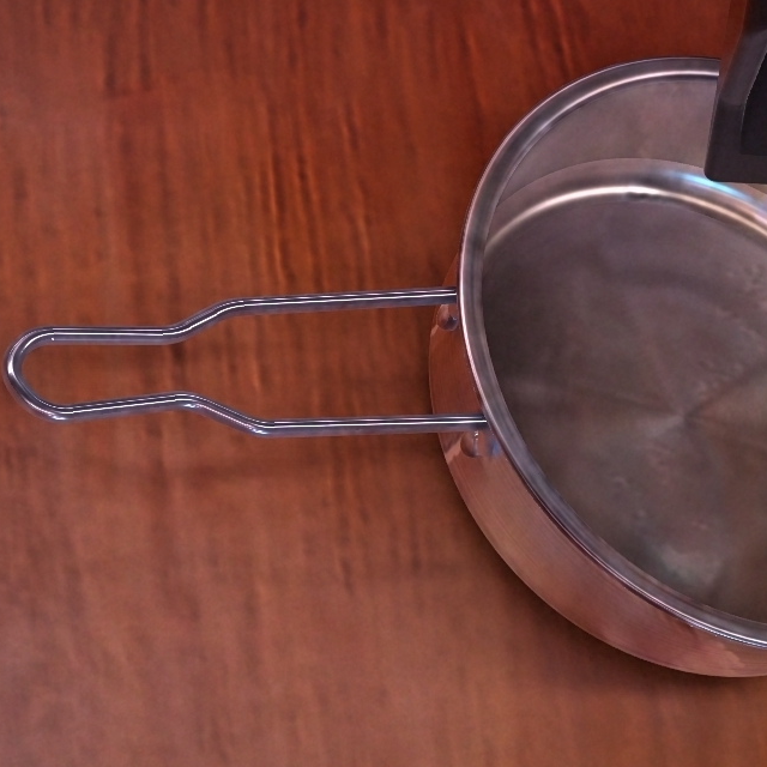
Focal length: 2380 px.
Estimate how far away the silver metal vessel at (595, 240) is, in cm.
37.4
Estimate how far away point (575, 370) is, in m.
0.37
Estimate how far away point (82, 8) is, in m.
0.37
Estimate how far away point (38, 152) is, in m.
0.35
